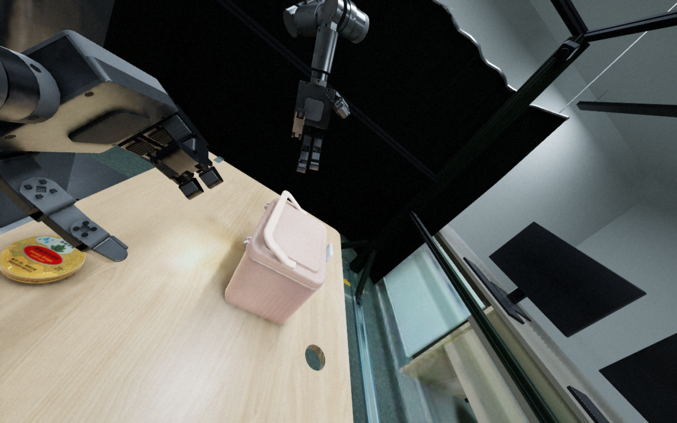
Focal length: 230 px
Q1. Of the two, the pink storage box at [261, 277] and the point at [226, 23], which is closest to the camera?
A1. Closer: the pink storage box at [261, 277]

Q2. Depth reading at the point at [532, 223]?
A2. Roughly 1.503 m.

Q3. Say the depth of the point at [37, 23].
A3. About 0.304 m.

